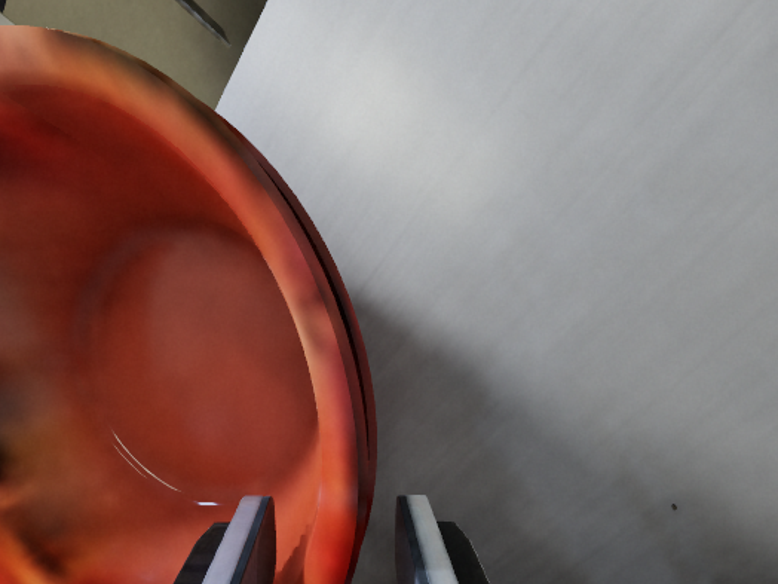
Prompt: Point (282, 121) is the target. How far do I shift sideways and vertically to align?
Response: Slide 0.019 m to the left and 0.109 m up.

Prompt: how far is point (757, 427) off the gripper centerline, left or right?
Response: I'd say 0.110 m to the right.

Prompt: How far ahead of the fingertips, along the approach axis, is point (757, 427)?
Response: Point (757, 427) is 0.010 m ahead.

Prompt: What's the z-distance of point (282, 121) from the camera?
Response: About 0.119 m.

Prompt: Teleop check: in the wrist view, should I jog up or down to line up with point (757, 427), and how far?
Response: Should be 0.022 m up.

